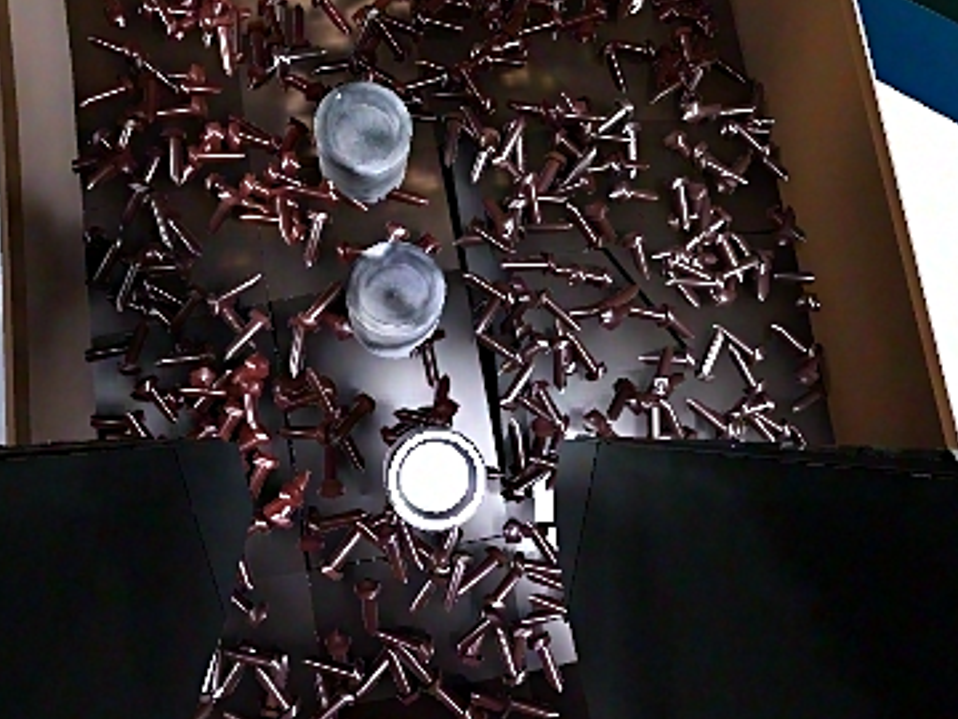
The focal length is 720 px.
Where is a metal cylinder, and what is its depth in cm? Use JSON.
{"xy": [352, 145], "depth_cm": 13.6}
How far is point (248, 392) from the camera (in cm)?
13.9
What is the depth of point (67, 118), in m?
0.147
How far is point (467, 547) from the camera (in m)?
0.143
